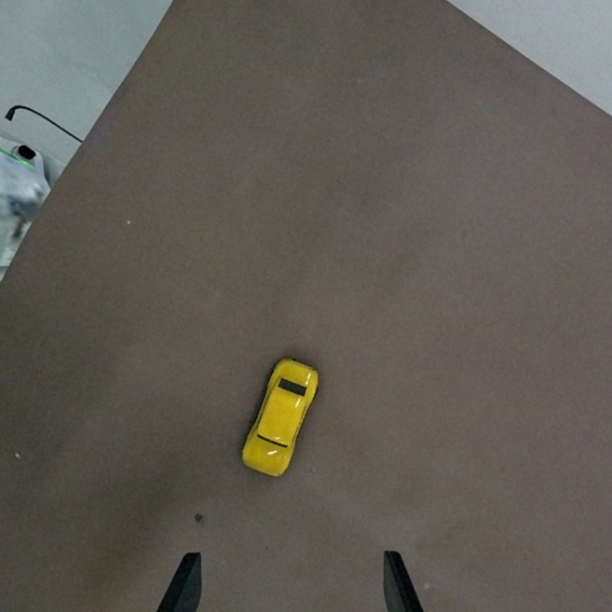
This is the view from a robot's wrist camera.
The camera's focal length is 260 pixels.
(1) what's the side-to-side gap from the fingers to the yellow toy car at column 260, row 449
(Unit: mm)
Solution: Left by 34 mm.
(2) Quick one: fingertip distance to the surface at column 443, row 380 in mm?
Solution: 203 mm.
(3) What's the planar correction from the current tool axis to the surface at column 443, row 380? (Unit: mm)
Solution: Right by 143 mm, up by 47 mm.
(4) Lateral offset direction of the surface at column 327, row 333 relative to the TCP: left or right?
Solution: Right.
